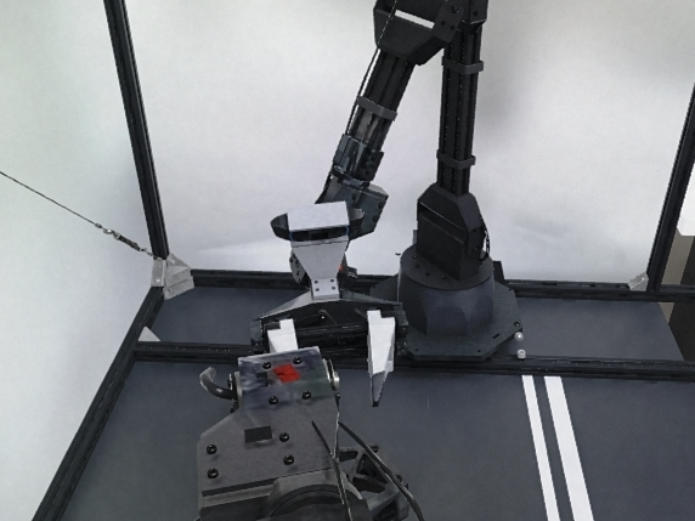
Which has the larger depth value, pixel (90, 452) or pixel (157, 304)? Pixel (157, 304).
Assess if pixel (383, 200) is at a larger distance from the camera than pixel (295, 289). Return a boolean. False
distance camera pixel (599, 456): 84.0 centimetres.
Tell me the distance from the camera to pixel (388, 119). 76.9 centimetres.
